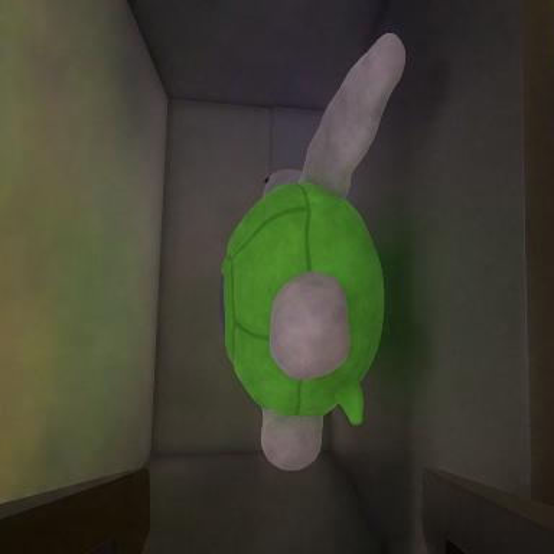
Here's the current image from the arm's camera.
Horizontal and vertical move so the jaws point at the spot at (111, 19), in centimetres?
12.4 to the left, 20.6 up

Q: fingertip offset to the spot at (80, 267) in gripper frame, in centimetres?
12.4 to the left, 4.6 up, 13.6 forward

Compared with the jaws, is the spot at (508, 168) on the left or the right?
right

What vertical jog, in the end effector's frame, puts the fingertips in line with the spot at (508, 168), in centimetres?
8.4 up

